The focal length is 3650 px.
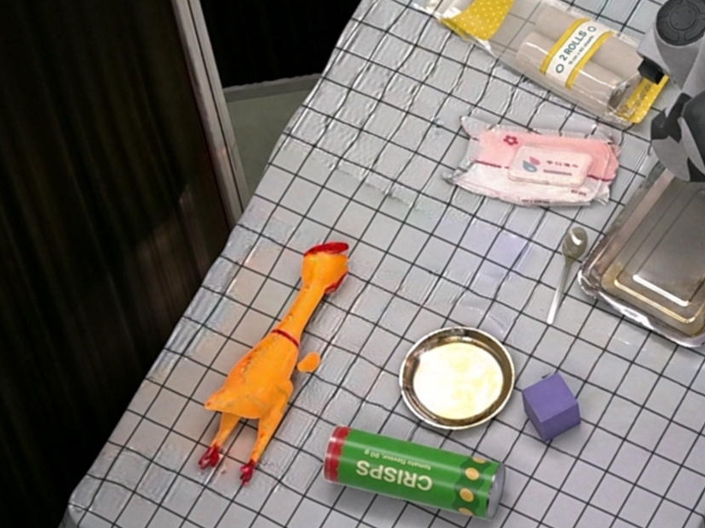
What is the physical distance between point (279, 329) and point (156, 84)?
1.094ft

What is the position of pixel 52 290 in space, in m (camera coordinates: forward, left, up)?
(4.553, 0.373, -0.033)

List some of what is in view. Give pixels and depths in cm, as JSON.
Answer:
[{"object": "orange rubber chicken", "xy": [265, 379], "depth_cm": 439.2}, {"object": "silver round plate", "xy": [469, 373], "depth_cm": 443.0}, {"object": "purple cube", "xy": [549, 397], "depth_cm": 434.3}]

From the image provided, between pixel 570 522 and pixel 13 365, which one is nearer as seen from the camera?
pixel 570 522

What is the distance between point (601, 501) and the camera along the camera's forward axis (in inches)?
170.15

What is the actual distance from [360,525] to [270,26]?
3.923 feet

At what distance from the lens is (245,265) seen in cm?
454.5

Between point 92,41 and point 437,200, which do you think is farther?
point 437,200

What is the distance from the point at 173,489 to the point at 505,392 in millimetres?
417

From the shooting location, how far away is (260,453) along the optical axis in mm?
4393

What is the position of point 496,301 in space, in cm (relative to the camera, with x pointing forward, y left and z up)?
(447.9, -17.7, -4.6)

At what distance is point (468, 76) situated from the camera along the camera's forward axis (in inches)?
183.21

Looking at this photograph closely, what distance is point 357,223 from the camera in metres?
4.56

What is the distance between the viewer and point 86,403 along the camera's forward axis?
15.698ft

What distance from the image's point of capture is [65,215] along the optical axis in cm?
446.7

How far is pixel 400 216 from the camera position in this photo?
179.42 inches

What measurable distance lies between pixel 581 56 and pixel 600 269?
0.29m
